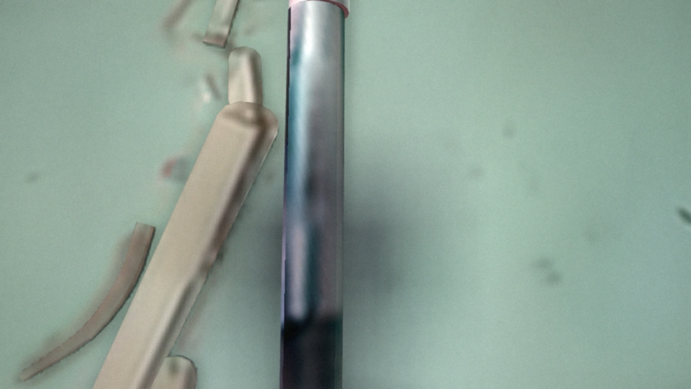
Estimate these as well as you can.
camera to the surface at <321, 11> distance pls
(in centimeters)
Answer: 12.2 centimeters
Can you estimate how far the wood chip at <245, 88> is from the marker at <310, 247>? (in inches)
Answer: 2.9 inches
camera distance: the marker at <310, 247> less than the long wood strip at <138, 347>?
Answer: Yes
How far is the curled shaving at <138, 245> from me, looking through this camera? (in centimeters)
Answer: 16.7 centimeters
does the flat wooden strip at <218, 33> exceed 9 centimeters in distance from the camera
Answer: Yes
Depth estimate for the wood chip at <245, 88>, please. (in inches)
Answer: 7.0 inches
